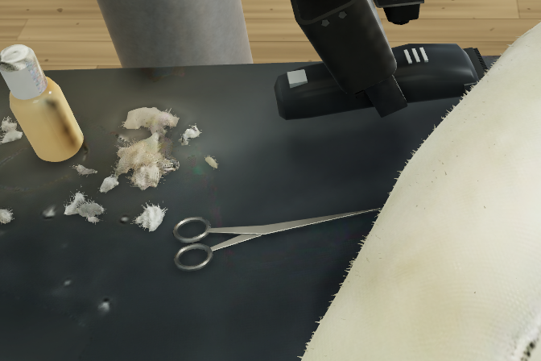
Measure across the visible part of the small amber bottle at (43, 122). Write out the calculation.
Physical span ≈ 4.1 cm
Edge pixels: (24, 132), (70, 110)
Span in the image = √((70 − 24)² + (132 − 110)²) = 51 px
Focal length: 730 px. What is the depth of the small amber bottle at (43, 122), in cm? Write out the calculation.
Depth = focal length × physical span ÷ span in the image = 730 × 4.1 ÷ 51 = 58.7 cm
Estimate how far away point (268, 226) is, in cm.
57.3
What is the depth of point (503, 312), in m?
0.280
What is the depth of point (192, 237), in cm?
57.0
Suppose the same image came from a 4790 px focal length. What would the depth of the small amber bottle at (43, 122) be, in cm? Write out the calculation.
Depth = focal length × physical span ÷ span in the image = 4790 × 4.1 ÷ 51 = 385.1 cm
